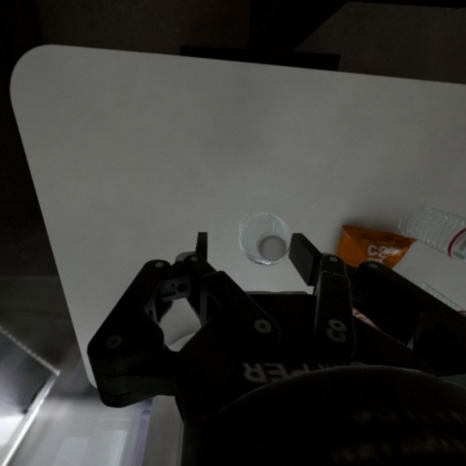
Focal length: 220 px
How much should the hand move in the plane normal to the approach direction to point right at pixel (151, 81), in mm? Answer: left 111, up 147
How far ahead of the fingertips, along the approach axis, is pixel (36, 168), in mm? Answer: 224
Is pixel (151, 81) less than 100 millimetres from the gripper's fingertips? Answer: Nope
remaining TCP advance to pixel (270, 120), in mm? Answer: 231
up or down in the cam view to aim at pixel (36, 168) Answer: up
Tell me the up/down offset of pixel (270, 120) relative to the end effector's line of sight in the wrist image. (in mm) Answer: up 96
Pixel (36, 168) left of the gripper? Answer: Yep
